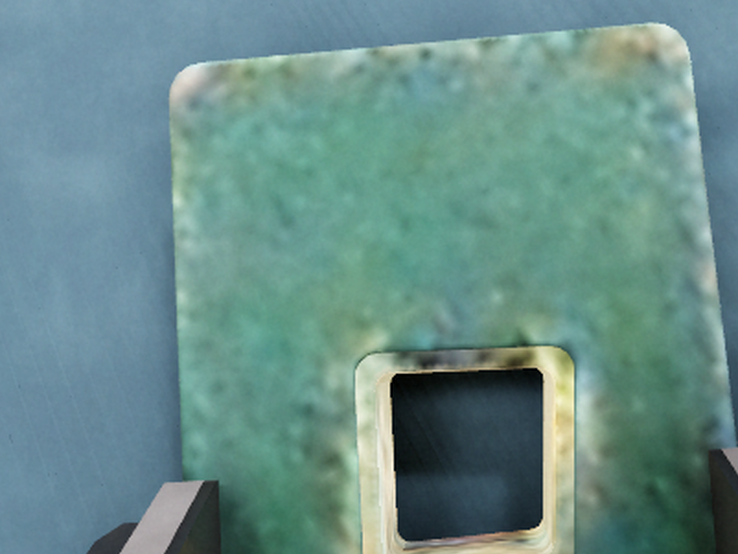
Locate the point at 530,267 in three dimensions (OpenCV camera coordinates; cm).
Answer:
(2.1, -0.1, 14.6)

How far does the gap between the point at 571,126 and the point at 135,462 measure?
0.09m

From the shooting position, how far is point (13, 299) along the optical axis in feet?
0.60

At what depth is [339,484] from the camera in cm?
14.7

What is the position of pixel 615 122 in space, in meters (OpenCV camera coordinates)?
(0.032, -0.020, 0.147)

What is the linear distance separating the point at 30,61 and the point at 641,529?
11.8cm

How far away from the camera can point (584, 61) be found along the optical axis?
0.15 m

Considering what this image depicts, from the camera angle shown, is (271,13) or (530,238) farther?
(271,13)

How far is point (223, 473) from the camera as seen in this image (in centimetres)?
14.8

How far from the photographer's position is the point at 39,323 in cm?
18.3

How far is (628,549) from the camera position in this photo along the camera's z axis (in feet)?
0.47

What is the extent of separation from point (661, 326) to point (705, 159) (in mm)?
43

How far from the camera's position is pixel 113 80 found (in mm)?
185

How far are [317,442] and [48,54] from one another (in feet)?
0.27

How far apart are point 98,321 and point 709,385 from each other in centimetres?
9.4

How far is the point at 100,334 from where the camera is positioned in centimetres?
18.2

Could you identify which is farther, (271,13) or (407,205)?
(271,13)

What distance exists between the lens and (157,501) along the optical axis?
142mm

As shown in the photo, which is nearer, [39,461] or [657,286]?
[657,286]

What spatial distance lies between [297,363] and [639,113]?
2.16 inches

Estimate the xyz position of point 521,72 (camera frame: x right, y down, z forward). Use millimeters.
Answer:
(20, -27, 148)
